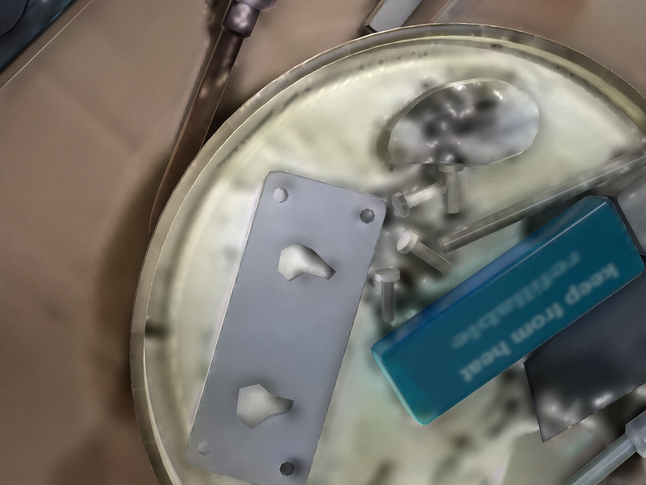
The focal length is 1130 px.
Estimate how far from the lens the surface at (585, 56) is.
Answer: 261 millimetres
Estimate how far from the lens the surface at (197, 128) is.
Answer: 282 millimetres
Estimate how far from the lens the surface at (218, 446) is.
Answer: 266 millimetres
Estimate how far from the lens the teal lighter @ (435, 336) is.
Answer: 263 millimetres
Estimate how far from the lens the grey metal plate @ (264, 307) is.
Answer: 263 millimetres
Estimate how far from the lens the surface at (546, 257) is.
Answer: 264 millimetres
